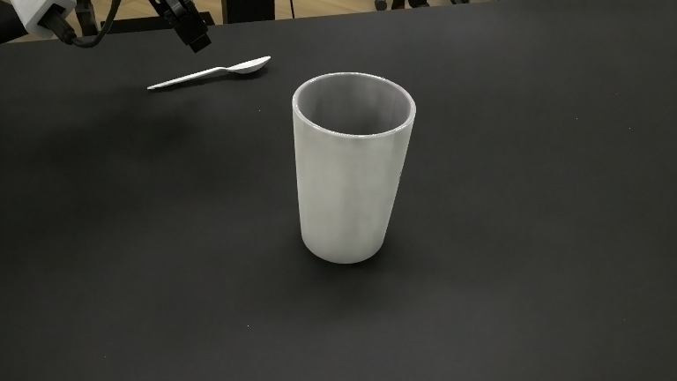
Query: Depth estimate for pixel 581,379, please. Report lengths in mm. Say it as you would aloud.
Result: Three hundred seventy-three millimetres
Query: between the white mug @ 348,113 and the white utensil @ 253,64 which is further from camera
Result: The white utensil
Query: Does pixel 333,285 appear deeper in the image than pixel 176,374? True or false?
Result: True
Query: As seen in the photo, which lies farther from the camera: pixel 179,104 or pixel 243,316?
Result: Pixel 179,104
